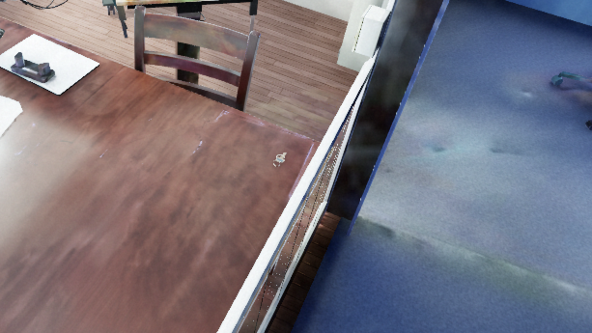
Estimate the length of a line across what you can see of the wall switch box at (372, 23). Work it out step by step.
Actual size ≈ 13.2 cm
Edges: (362, 54), (378, 6)
Size in pixels = √((378 - 362)² + (54 - 6)²) = 51 px
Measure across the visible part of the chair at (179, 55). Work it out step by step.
Actual size ≈ 42.0 cm
Edges: (134, 45), (252, 72)
Size in pixels = √((252 - 134)² + (72 - 45)²) = 121 px
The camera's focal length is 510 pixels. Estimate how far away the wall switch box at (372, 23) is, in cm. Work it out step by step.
Distance = focal length · actual size / size in pixels = 510 · 13.2 / 51 = 132.0 cm
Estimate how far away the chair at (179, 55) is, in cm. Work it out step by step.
Distance = focal length · actual size / size in pixels = 510 · 42.0 / 121 = 177.0 cm
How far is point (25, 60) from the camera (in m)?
1.72
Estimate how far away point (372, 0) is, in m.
2.79
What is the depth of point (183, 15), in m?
2.17
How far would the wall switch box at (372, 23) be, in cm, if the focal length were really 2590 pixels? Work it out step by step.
Distance = focal length · actual size / size in pixels = 2590 · 13.2 / 51 = 670.4 cm
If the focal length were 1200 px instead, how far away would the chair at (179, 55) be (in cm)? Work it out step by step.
Distance = focal length · actual size / size in pixels = 1200 · 42.0 / 121 = 416.5 cm
